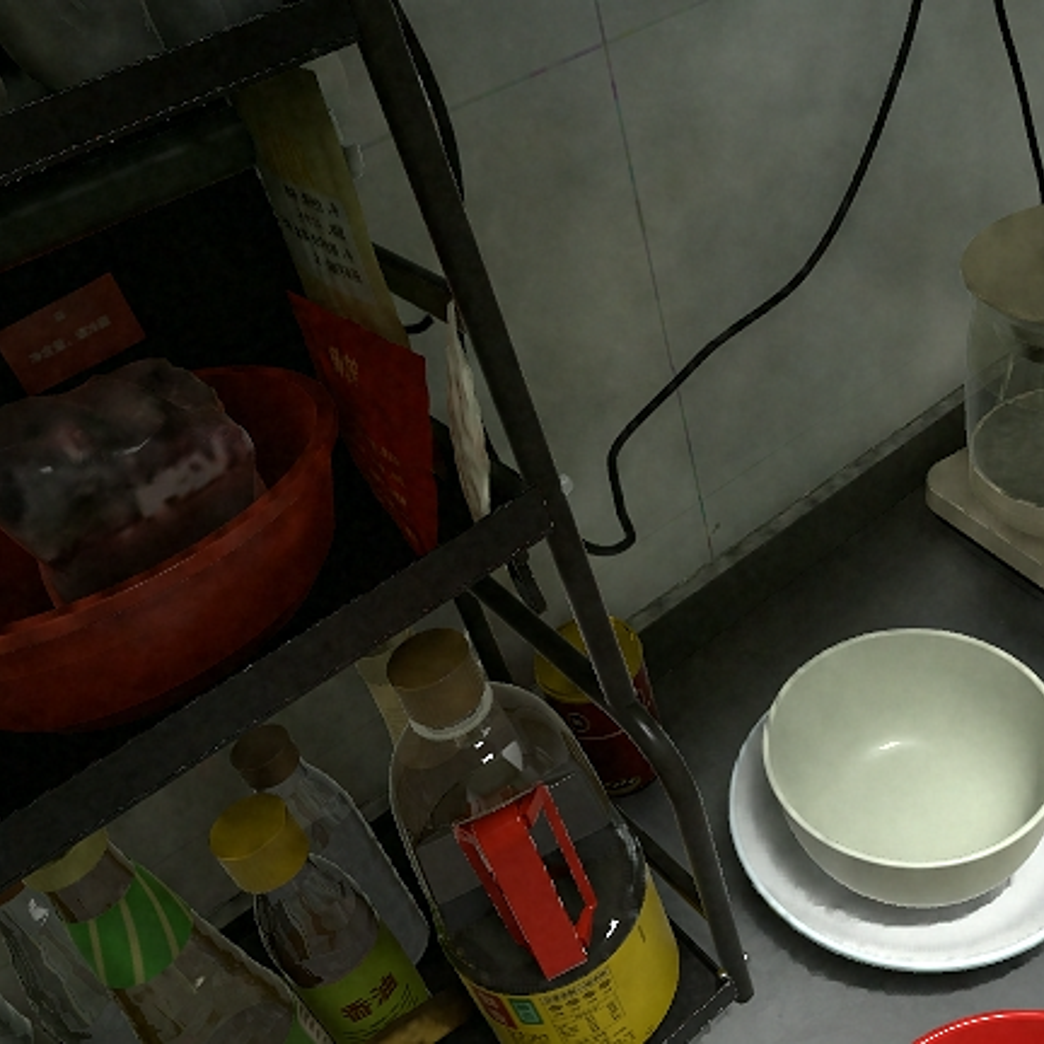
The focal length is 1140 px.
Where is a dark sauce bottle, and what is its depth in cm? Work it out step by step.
Pixel: (547, 975)
Opposite edges: (432, 912), (635, 837)
Span in the image = √((635 − 432)² + (912 − 837)²) = 216 px
True span ≈ 9.2 cm
Distance = focal length × true span / span in the image = 1140 × 9.2 / 216 = 48.6 cm
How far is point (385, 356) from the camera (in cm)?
36.6
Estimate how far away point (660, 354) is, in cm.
64.4
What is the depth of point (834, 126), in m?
0.658
